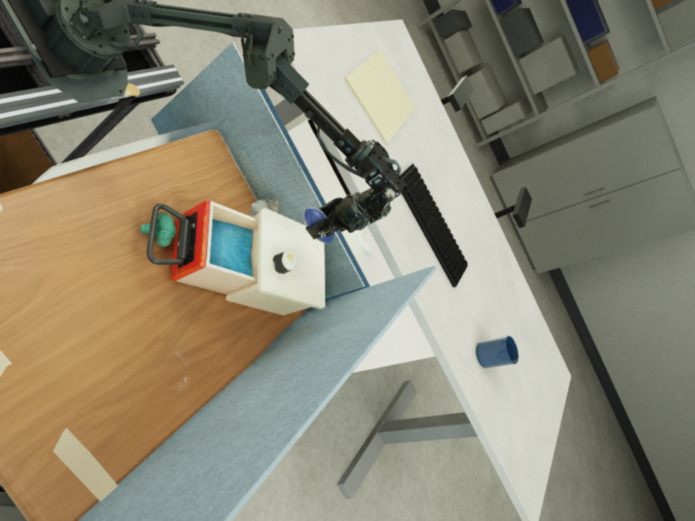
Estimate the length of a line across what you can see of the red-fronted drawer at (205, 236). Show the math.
Physical size ≈ 14.6 cm
Edge pixels: (198, 286), (211, 201)
Apparent size = √((211 − 198)² + (286 − 201)²) = 86 px
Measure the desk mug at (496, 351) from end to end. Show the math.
Physical size ≈ 12.2 cm
Edge pixels: (476, 355), (517, 348)
Apparent size = √((517 − 476)² + (355 − 348)²) = 42 px
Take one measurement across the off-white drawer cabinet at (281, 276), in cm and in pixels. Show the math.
Physical size ≈ 17.6 cm
Edge pixels: (272, 312), (296, 221)
Apparent size = √((296 − 272)² + (312 − 221)²) = 94 px
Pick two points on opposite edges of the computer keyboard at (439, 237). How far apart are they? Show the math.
Physical size ≈ 35.6 cm
Edge pixels: (403, 170), (461, 278)
Apparent size = √((461 − 403)² + (278 − 170)²) = 123 px
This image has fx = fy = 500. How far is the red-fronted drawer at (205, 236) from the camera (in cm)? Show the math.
Depth = focal length × physical size ÷ apparent size = 500 × 14.6 ÷ 86 = 84.9 cm
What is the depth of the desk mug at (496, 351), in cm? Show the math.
Depth = focal length × physical size ÷ apparent size = 500 × 12.2 ÷ 42 = 145.2 cm
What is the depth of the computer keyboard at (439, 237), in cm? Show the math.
Depth = focal length × physical size ÷ apparent size = 500 × 35.6 ÷ 123 = 144.7 cm
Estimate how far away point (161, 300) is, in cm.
79.8
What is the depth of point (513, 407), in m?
1.538
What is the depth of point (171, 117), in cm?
107.8
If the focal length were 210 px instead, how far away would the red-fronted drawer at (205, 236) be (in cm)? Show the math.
Depth = focal length × physical size ÷ apparent size = 210 × 14.6 ÷ 86 = 35.7 cm
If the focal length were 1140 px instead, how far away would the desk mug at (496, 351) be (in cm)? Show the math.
Depth = focal length × physical size ÷ apparent size = 1140 × 12.2 ÷ 42 = 331.1 cm
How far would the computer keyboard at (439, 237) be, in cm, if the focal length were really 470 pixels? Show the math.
Depth = focal length × physical size ÷ apparent size = 470 × 35.6 ÷ 123 = 136.0 cm
